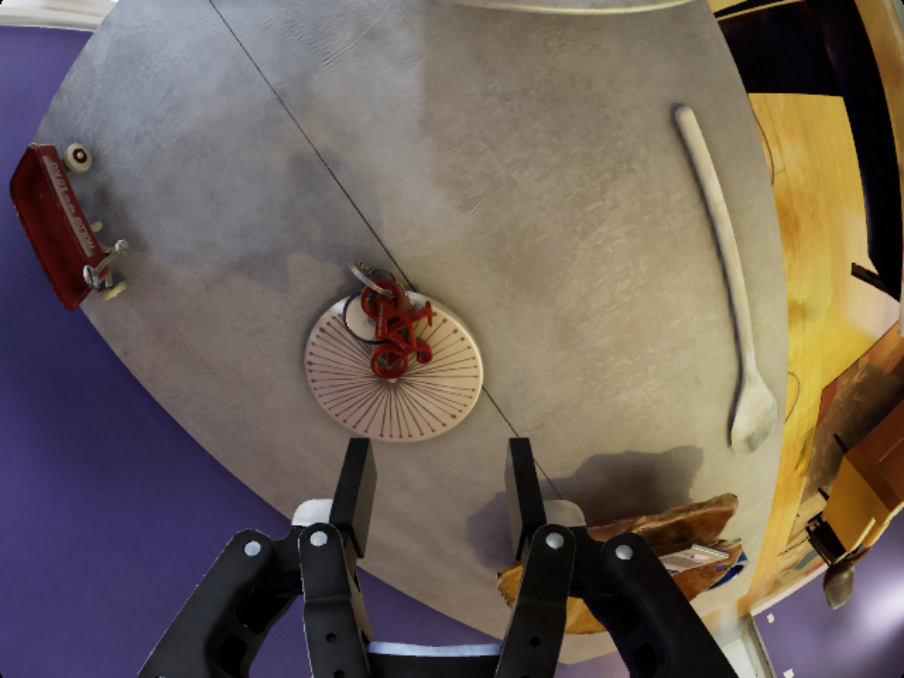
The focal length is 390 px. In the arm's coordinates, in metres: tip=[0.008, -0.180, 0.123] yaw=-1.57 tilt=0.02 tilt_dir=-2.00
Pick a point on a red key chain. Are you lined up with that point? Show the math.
Red key chain: pixel (376, 310)
Going straight down, the gripper lands at: (441, 341)
Gap right in the picture ≈ -0.032 m
Gap up in the picture ≈ 0.021 m
Picture right, in the arm's axes = (cos(yaw), sin(yaw)) = (cos(-1.57), sin(-1.57)) = (0.001, -1.000)
Picture up, in the arm's axes = (-sin(yaw), cos(yaw)) = (1.000, 0.001)
Move = gap right × picture right + gap up × picture up = -0.032 × (0.001, -1.000) + 0.021 × (1.000, 0.001) = (0.021, 0.032) m
New position = tip + move = (0.008, -0.180) + (0.021, 0.032) = (0.029, -0.148) m
Distance to move = √(0.021² + 0.032²) = 0.038 m
Lined up (within 0.02 m)? 0.038 ≥ 0.02, so no
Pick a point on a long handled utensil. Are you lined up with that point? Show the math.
Long handled utensil: pixel (756, 421)
Going straight down, the gripper lands at: (441, 341)
Gap right in the picture ≈ 0.266 m
Gap up in the picture ≈ -0.084 m
Picture right, in the arm's axes = (cos(yaw), sin(yaw)) = (cos(-1.57), sin(-1.57)) = (0.001, -1.000)
Picture up, in the arm's axes = (-sin(yaw), cos(yaw)) = (1.000, 0.001)
Move = gap right × picture right + gap up × picture up = 0.266 × (0.001, -1.000) + (-0.084) × (1.000, 0.001) = (-0.084, -0.266) m
New position = tip + move = (0.008, -0.180) + (-0.084, -0.266) = (-0.076, -0.446) m
Distance to move = √((-0.084)² + (-0.266)²) = 0.279 m
Lined up (within 0.02 m)? 0.279 ≥ 0.02, so no
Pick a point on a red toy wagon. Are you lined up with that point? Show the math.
Red toy wagon: pixel (68, 263)
Going straight down, the gripper lands at: (441, 341)
Gap right in the picture ≈ -0.233 m
Gap up in the picture ≈ 0.066 m
Picture right, in the arm's axes = (cos(yaw), sin(yaw)) = (cos(-1.57), sin(-1.57)) = (0.001, -1.000)
Picture up, in the arm's axes = (-sin(yaw), cos(yaw)) = (1.000, 0.001)
Move = gap right × picture right + gap up × picture up = -0.233 × (0.001, -1.000) + 0.066 × (1.000, 0.001) = (0.066, 0.233) m
New position = tip + move = (0.008, -0.180) + (0.066, 0.233) = (0.074, 0.053) m
Distance to move = √(0.066² + 0.233²) = 0.242 m
Lined up (within 0.02 m)? 0.242 ≥ 0.02, so no
